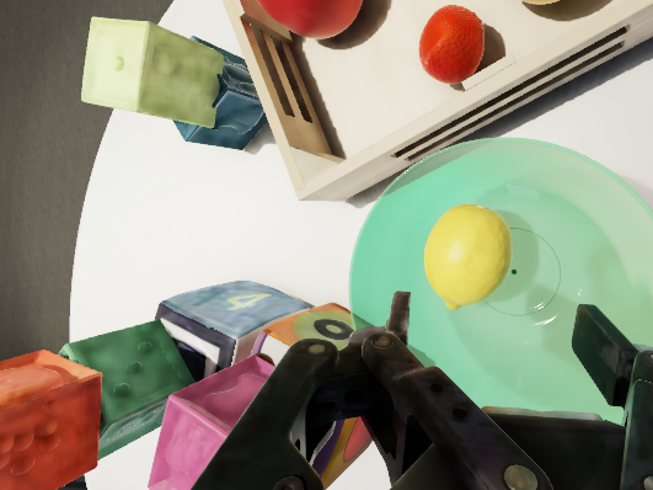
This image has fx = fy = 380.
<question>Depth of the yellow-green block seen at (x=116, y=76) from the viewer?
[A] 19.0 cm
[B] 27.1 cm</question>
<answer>B</answer>
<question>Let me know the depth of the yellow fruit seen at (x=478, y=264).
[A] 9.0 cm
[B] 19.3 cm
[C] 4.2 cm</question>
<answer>B</answer>
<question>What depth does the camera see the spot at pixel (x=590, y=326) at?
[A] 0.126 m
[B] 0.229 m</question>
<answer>A</answer>
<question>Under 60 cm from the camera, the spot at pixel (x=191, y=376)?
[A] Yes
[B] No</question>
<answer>A</answer>
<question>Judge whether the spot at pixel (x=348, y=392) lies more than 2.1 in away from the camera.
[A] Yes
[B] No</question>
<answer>A</answer>
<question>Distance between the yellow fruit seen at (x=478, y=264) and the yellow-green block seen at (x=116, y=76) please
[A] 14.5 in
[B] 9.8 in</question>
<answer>B</answer>
